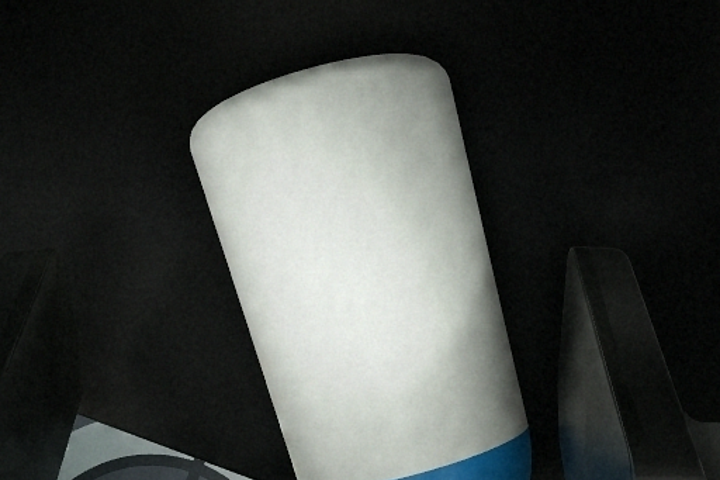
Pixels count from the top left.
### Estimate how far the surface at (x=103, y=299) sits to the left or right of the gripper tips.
3.1 centimeters to the left

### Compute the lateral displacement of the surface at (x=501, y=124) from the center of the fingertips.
2.5 centimeters to the right

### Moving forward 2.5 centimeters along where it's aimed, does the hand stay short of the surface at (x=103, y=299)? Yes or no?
no

